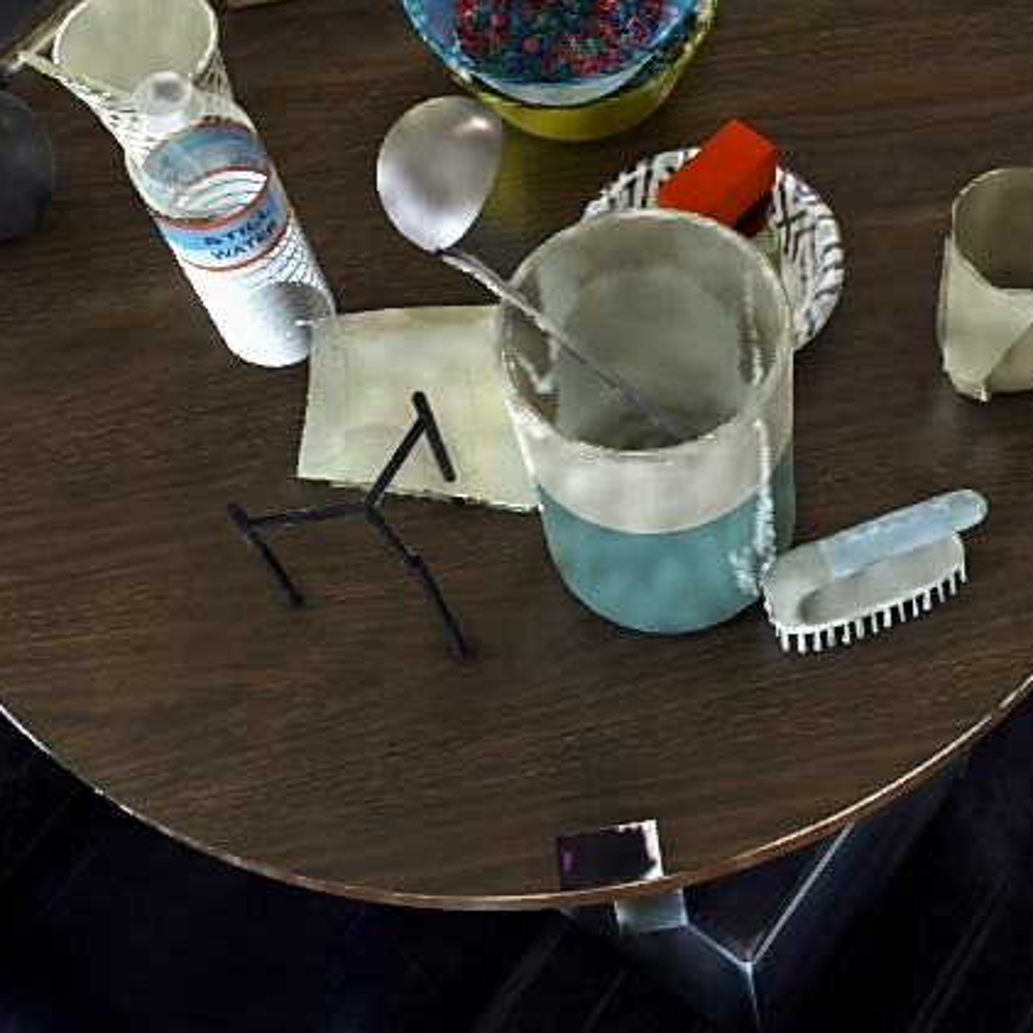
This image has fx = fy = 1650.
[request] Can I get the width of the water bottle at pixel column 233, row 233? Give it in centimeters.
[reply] 6.2 cm
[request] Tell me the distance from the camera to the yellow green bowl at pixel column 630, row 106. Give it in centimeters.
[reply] 94.8 cm
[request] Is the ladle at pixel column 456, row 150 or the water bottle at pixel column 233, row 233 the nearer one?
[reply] the ladle
